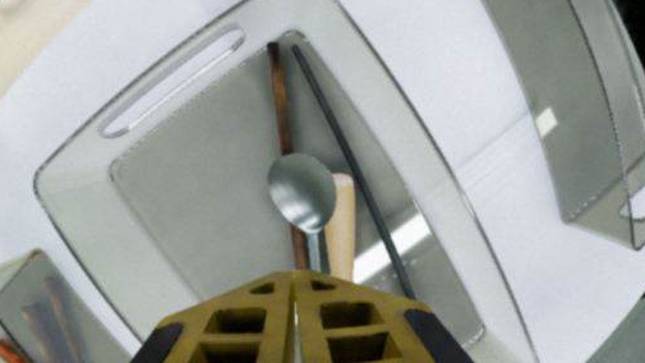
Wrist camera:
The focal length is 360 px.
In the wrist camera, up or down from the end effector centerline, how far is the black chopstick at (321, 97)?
0.014 m up
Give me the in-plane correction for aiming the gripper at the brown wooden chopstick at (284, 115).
0.002 m to the left and 0.005 m up
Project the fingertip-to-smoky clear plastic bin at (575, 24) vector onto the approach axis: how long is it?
0.082 m
